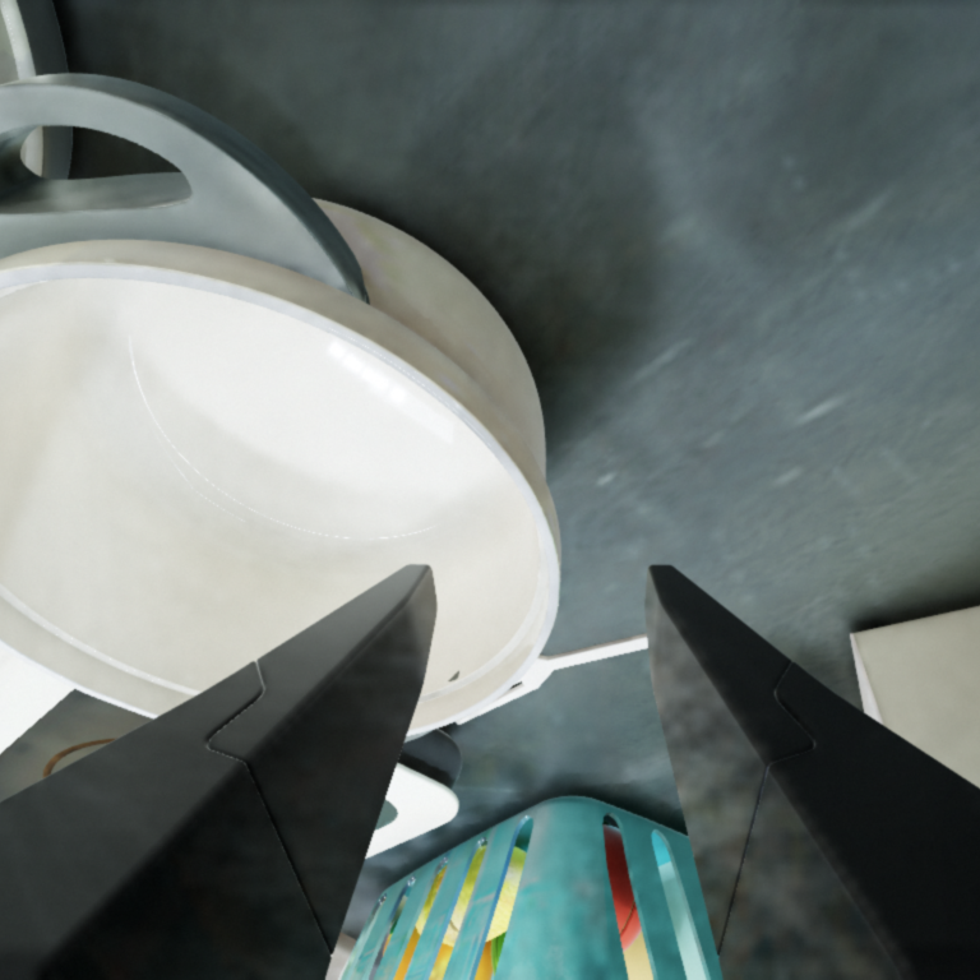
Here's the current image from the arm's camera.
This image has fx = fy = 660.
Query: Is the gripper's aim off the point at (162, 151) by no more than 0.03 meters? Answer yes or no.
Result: No
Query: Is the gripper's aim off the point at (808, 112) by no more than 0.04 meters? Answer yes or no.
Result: No
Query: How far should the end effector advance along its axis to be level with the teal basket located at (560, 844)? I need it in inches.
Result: 2.4 inches along the approach axis.
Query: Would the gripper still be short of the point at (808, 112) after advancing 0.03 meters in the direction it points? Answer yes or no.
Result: Yes
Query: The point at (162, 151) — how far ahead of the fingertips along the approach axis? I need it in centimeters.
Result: 0.6 centimeters forward.
